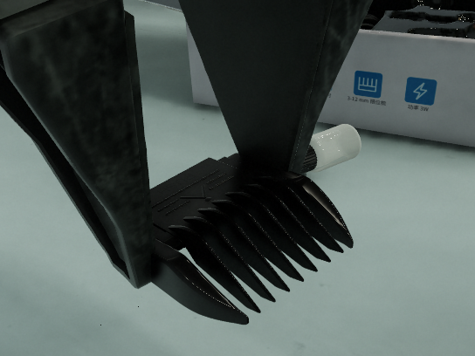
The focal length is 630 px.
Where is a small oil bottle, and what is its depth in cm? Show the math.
Pixel: (334, 139)
Opposite edges: (326, 130), (339, 163)
Apparent span = √((339 - 326)² + (163 - 130)²) = 35 px
Real span ≈ 2.0 cm
Distance from the camera = focal length × real span / apparent span = 630 × 2.0 / 35 = 36.0 cm
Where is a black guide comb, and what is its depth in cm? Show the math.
Pixel: (242, 193)
Opposite edges: (157, 286), (307, 177)
Apparent span = √((307 - 157)² + (286 - 177)²) = 185 px
Real span ≈ 5.0 cm
Distance from the camera = focal length × real span / apparent span = 630 × 5.0 / 185 = 17.0 cm
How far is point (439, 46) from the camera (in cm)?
33.9
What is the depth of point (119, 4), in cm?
9.9
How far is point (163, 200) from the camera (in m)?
0.168
